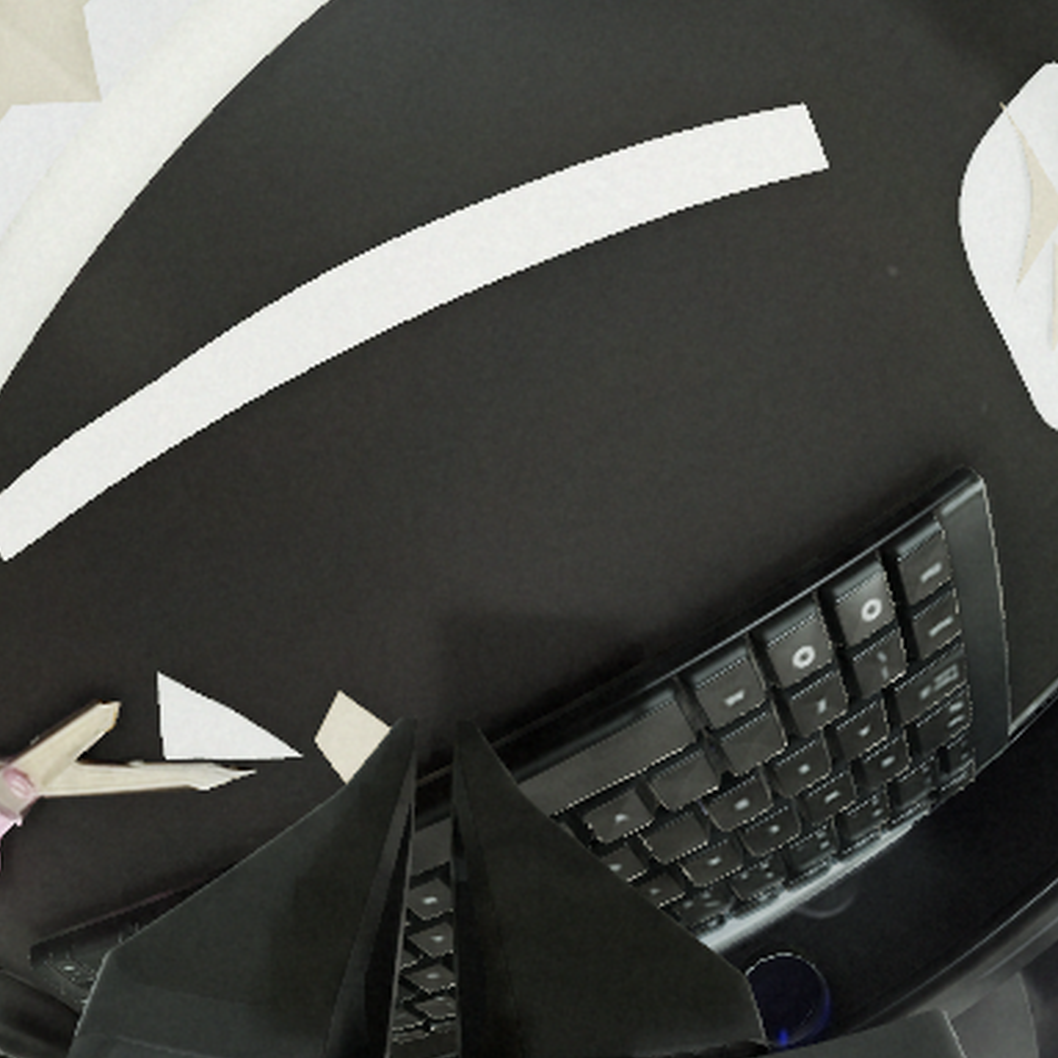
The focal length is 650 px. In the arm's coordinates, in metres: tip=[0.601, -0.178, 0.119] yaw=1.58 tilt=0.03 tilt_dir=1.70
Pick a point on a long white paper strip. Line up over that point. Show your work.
Long white paper strip: at (236, 374)
Spot straight below the gripper: (434, 650)
Error right in the image ≈ -0.039 m
Error up in the image ≈ 0.061 m
Image right, in the arm's axes = (cos(yaw), sin(yaw)) = (cos(1.58), sin(1.58)) = (-0.009, 1.000)
Image up, in the arm's axes = (-sin(yaw), cos(yaw)) = (-1.000, -0.009)
Move = error right * image right + error up * image up = -0.039 * (-0.009, 1.000) + 0.061 * (-1.000, -0.009) = (-0.061, -0.040) m
New position = tip + move = (0.601, -0.178) + (-0.061, -0.040) = (0.540, -0.218) m
Length of the move = sqrt((-0.061)^2 + (-0.040)^2) = 0.073 m
Lined up before the move (within 0.02 m)? 0.073 >= 0.02, so no
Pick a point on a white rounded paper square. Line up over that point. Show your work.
White rounded paper square: at (1006, 205)
Spot straight below the gripper: (434, 650)
Error right in the image ≈ 0.131 m
Error up in the image ≈ 0.121 m
Image right, in the arm's axes = (cos(yaw), sin(yaw)) = (cos(1.58), sin(1.58)) = (-0.009, 1.000)
Image up, in the arm's axes = (-sin(yaw), cos(yaw)) = (-1.000, -0.009)
Move = error right * image right + error up * image up = 0.131 * (-0.009, 1.000) + 0.121 * (-1.000, -0.009) = (-0.122, 0.130) m
New position = tip + move = (0.601, -0.178) + (-0.122, 0.130) = (0.479, -0.048) m
Length of the move = sqrt((-0.122)^2 + 0.130^2) = 0.178 m
Lined up before the move (within 0.02 m)? 0.178 >= 0.02, so no
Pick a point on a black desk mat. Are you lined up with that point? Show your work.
Black desk mat: at (633, 377)
Spot straight below the gripper: (434, 650)
Error right in the image ≈ 0.037 m
Error up in the image ≈ 0.063 m
Image right, in the arm's axes = (cos(yaw), sin(yaw)) = (cos(1.58), sin(1.58)) = (-0.009, 1.000)
Image up, in the arm's axes = (-sin(yaw), cos(yaw)) = (-1.000, -0.009)
Move = error right * image right + error up * image up = 0.037 * (-0.009, 1.000) + 0.063 * (-1.000, -0.009) = (-0.063, 0.036) m
New position = tip + move = (0.601, -0.178) + (-0.063, 0.036) = (0.538, -0.142) m
Length of the move = sqrt((-0.063)^2 + 0.036^2) = 0.073 m
Lined up (within 0.02 m)? 0.073 >= 0.02, so no
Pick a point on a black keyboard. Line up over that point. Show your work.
Black keyboard: at (857, 752)
Spot straight below the gripper: (434, 650)
Error right in the image ≈ 0.109 m
Error up in the image ≈ -0.020 m
Image right, in the arm's axes = (cos(yaw), sin(yaw)) = (cos(1.58), sin(1.58)) = (-0.009, 1.000)
Image up, in the arm's axes = (-sin(yaw), cos(yaw)) = (-1.000, -0.009)
Move = error right * image right + error up * image up = 0.109 * (-0.009, 1.000) + (-0.020) * (-1.000, -0.009) = (0.019, 0.109) m
New position = tip + move = (0.601, -0.178) + (0.019, 0.109) = (0.620, -0.069) m
Length of the move = sqrt(0.019^2 + 0.109^2) = 0.111 m
Lined up before the move (within 0.02 m)? 0.111 >= 0.02, so no
